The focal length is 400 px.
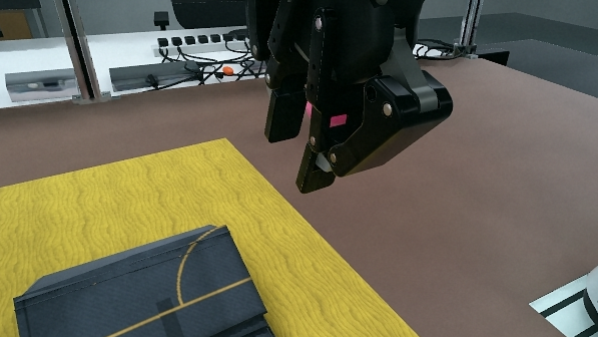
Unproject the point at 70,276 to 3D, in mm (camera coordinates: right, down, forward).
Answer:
(-175, 83, 325)

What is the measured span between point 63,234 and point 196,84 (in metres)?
0.788

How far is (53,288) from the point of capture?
29.8 cm

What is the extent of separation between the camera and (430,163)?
29.53 inches

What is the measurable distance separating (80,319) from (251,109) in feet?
2.401

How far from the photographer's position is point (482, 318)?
1.444 ft

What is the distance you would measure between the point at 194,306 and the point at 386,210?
15.22 inches

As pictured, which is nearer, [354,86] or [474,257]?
[354,86]

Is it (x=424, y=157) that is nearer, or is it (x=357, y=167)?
(x=357, y=167)

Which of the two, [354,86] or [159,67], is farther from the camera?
[159,67]

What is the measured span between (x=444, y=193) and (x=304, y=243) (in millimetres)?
345

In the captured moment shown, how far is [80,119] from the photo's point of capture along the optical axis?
917mm

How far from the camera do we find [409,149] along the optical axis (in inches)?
31.49

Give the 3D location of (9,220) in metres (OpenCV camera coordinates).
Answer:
(-0.308, 0.056, 0.458)

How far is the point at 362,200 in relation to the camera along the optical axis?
0.647m

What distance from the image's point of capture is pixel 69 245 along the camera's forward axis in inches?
16.58

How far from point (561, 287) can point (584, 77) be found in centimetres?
147.0

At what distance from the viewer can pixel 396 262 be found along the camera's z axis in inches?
20.54

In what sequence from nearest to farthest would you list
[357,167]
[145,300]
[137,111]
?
[357,167]
[145,300]
[137,111]

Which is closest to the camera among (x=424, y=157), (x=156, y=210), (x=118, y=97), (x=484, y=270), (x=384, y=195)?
(x=156, y=210)

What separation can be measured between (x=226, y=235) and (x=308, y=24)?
0.696 feet

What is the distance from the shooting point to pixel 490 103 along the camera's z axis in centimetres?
102.8

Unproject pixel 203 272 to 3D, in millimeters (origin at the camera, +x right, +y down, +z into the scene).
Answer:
(-74, 81, 321)
